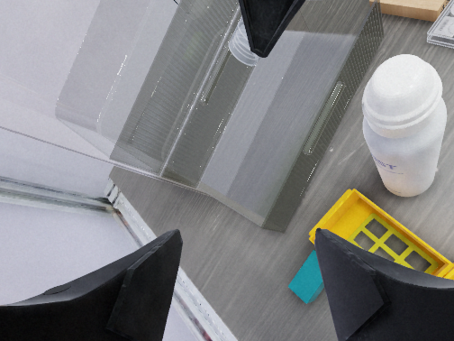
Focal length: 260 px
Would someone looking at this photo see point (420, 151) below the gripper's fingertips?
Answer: no
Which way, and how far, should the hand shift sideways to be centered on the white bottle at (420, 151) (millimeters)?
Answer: 96 millimeters to the right
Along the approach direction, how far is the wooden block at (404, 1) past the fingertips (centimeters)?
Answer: 23.8 centimeters
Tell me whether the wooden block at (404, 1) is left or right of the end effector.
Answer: right
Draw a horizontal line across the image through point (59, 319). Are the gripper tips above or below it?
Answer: above
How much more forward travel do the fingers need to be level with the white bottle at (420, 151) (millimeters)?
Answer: 26 millimeters
